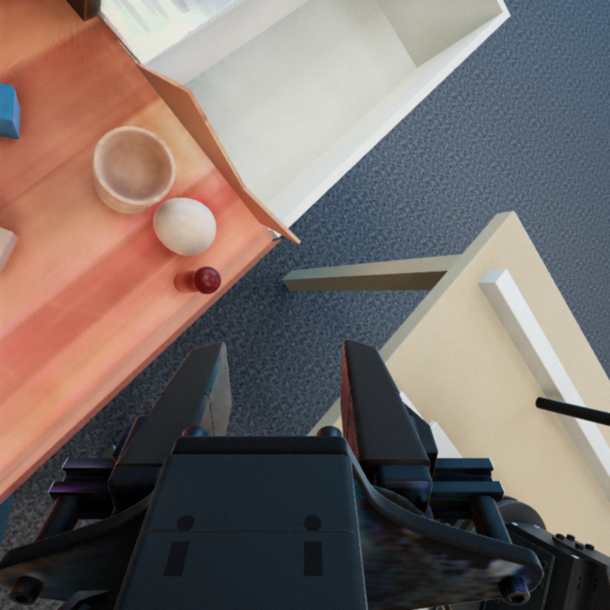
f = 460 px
For the white ball at [185, 226] and the point at [478, 421], whose distance to the camera is larger?
point at [478, 421]
What's the range from the camera to the dark red wooden pin at [191, 283]? I need it in cm. Leave out the unit.
29.6
For this image, determine the depth of the point at [390, 545]. I need it in cm. Leave out the unit.
8.0
Please report the distance between the lens and the beige container at [130, 188]. I need it in cm. Leave out the unit.
28.6
depth of the point at [478, 101]
I need it in cm. Leave out the unit.
118.9
Say which is more distant from the camera: the point at [59, 536] or the point at [116, 167].
point at [116, 167]
